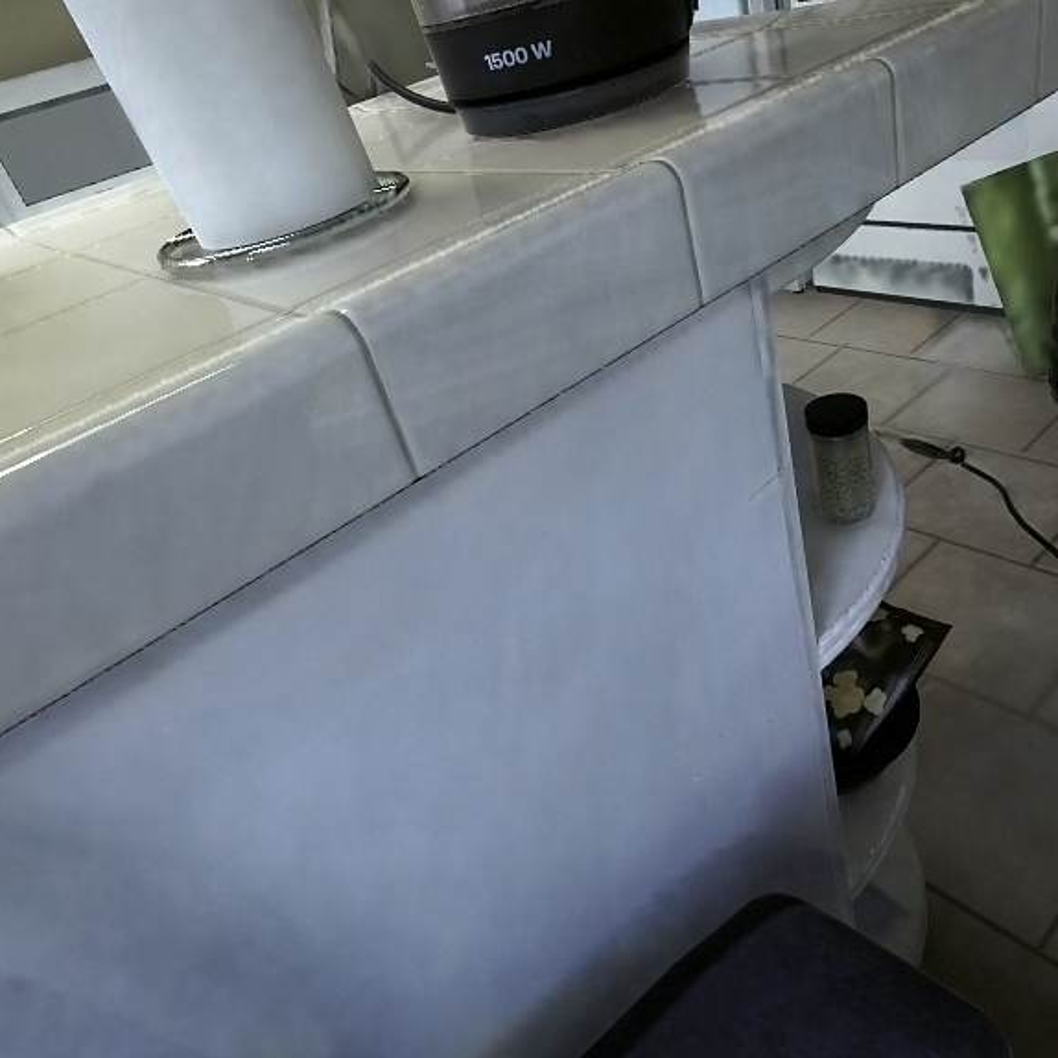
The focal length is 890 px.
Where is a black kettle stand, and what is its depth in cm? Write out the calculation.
Pixel: (579, 105)
Edges: (464, 131), (690, 68)
Apparent size = √((690 - 464)² + (131 - 68)²) = 235 px
True size ≈ 13.8 cm
Depth = focal length × true size / apparent size = 890 × 13.8 / 235 = 52.3 cm
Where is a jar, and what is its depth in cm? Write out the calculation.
Pixel: (837, 461)
Edges: (815, 480), (873, 472)
Apparent size = √((873 - 815)² + (480 - 472)²) = 59 px
True size ≈ 4.2 cm
Depth = focal length × true size / apparent size = 890 × 4.2 / 59 = 63.4 cm
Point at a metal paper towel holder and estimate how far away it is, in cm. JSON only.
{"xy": [395, 194], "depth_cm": 42.1}
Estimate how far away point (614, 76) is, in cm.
48.4
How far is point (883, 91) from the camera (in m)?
0.43
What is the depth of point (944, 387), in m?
2.02
